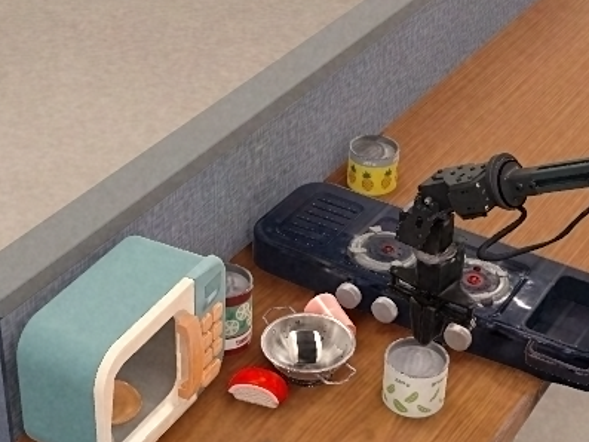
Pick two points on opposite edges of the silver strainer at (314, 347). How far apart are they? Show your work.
Physical size ~ 9.8 cm
Edges: (261, 347), (355, 347)
Apparent size = 355 - 261 = 94 px
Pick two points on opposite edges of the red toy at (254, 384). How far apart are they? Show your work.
Physical size ~ 5.9 cm
Edges: (231, 379), (287, 393)
Apparent size = sqrt((287 - 231)**2 + (393 - 379)**2) = 58 px
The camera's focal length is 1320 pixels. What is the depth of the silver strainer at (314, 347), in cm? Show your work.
Distance from the camera = focal length * physical size / apparent size = 1320 * 9.8 / 94 = 137.6 cm
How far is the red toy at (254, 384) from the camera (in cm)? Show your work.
Distance from the camera = focal length * physical size / apparent size = 1320 * 5.9 / 58 = 134.3 cm
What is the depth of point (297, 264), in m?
1.511
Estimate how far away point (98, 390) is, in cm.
118.5
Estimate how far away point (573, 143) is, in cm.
181.5
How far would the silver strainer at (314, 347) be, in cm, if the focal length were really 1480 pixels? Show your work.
Distance from the camera = focal length * physical size / apparent size = 1480 * 9.8 / 94 = 154.3 cm
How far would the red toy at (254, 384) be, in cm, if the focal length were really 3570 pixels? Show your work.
Distance from the camera = focal length * physical size / apparent size = 3570 * 5.9 / 58 = 363.2 cm
